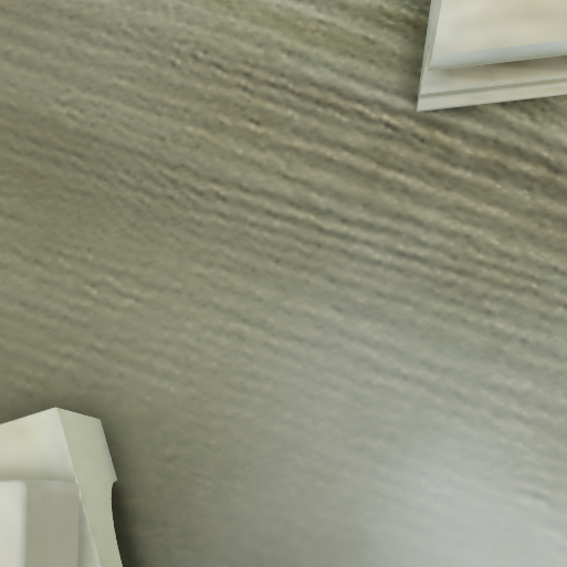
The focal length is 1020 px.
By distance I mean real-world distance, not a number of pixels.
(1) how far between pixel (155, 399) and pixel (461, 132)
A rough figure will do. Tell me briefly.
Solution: It comes to 8 centimetres.
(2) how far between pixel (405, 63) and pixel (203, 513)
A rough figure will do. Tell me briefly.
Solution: It comes to 10 centimetres.
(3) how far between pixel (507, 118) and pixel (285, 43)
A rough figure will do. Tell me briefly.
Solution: It comes to 5 centimetres.
